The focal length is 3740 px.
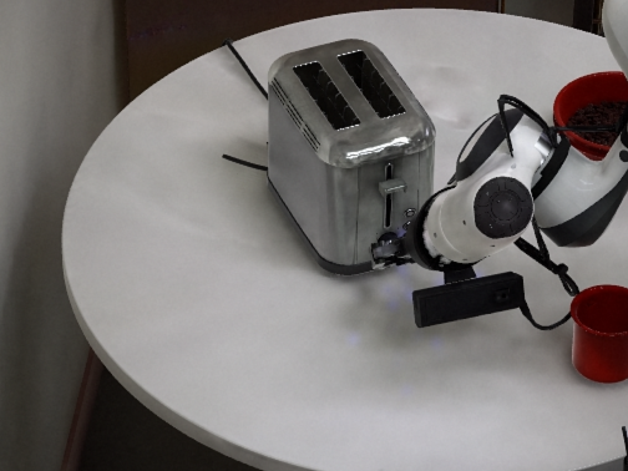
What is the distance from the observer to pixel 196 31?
5392 mm

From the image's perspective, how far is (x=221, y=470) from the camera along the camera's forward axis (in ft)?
17.59

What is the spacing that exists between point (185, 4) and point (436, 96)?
667 millimetres

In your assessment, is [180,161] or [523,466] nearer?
[523,466]

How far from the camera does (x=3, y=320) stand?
4667mm

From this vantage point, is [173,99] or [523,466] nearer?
[523,466]

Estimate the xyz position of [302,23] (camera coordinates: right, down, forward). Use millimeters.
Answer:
(-16, -280, 4934)

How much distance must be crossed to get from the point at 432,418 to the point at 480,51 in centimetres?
71.6

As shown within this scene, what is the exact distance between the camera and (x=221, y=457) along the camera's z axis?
17.655 ft

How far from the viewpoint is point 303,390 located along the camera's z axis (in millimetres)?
4373

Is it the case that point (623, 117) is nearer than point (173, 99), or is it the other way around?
point (623, 117)

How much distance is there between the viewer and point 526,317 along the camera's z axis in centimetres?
436.4

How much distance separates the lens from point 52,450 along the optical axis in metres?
5.16

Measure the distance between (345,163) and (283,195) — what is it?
20.4 cm

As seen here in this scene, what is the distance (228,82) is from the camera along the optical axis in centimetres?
483.3

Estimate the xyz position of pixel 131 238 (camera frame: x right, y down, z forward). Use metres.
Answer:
(-0.224, 0.004, 4.588)

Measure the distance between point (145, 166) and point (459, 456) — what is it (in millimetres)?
654
